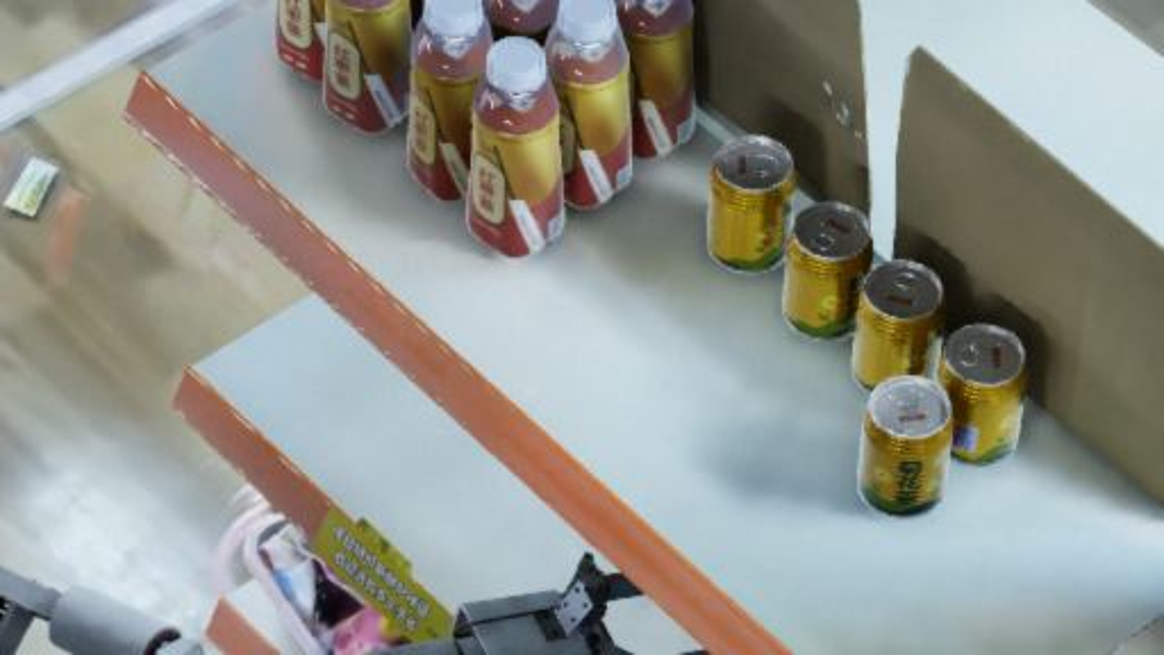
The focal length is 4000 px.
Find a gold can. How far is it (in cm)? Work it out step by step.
Location: (755, 224)
Edge pixels: (746, 274), (755, 134)
Apparent size = √((755 − 746)² + (274 − 134)²) = 140 px
Actual size ≈ 10.7 cm
Depth = focal length × actual size ÷ apparent size = 4000 × 10.7 ÷ 140 = 305.7 cm
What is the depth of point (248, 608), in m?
3.707
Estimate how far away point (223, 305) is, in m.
4.729
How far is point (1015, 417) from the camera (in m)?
2.888
